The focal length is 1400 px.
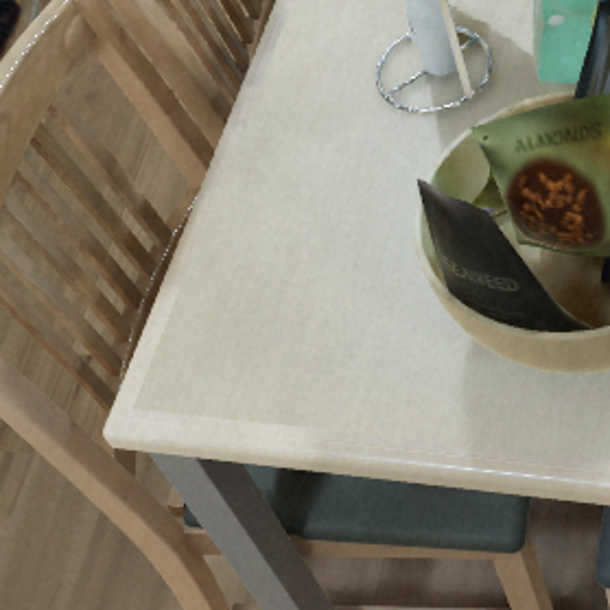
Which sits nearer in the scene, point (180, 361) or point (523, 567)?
point (180, 361)

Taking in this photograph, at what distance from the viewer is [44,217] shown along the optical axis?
2.58m

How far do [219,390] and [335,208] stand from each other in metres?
0.22

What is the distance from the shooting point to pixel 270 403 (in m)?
1.27

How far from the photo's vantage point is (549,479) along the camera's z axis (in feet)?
3.78

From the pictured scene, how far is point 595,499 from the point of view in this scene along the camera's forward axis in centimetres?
114.8

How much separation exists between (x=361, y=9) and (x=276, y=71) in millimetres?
119

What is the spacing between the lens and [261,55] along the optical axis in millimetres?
1538

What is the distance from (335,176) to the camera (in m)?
1.41

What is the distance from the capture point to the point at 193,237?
1.41 m

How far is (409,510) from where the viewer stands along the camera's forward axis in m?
1.54

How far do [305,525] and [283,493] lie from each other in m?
0.05

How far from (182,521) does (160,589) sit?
481mm

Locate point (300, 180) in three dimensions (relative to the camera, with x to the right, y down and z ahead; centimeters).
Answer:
(-0.4, -12.5, 141.5)

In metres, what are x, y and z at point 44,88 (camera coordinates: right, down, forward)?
(-0.270, -0.226, 1.500)
